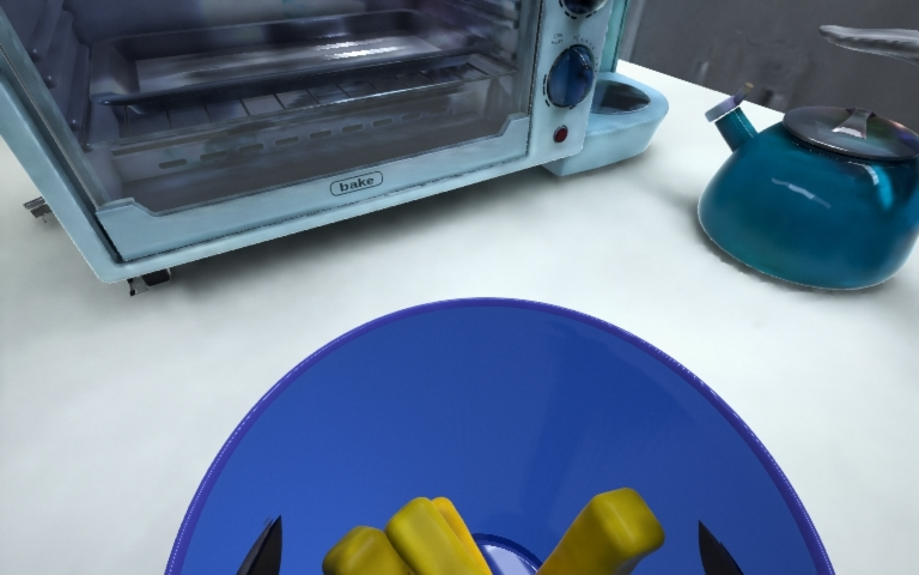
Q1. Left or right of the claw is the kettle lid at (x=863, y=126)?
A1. right

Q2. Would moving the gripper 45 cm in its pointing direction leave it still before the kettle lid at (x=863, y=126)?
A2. Nope

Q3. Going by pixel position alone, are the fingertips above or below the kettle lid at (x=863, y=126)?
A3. Below

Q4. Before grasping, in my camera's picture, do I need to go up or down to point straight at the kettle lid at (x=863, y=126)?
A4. up

